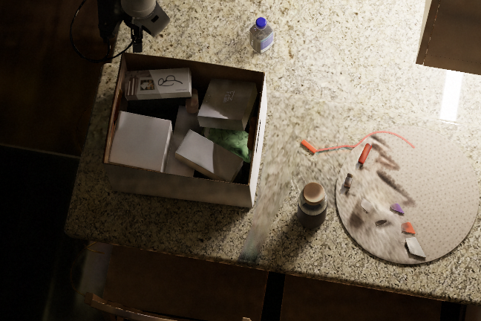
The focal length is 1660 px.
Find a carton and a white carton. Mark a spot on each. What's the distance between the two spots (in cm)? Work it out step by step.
Carton: at (239, 99), depth: about 445.8 cm
White carton: at (211, 156), depth: about 440.2 cm
Gap across the image: about 16.9 cm
Depth gap = 445.8 - 440.2 = 5.6 cm
Total distance = sqrt(gap across the image^2 + depth gap^2) = sqrt(16.9^2 + 5.6^2) = 17.8 cm
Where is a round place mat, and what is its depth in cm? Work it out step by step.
Position in the image: (444, 183)
Opposite edges: (335, 195), (479, 195)
Size in pixels = 479 - 335 = 144 px
True size: about 39.7 cm
Distance = focal length * true size / size in pixels = 1660 * 39.7 / 144 = 457.7 cm
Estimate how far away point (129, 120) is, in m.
4.412
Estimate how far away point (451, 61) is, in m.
4.142
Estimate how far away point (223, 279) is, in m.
4.867
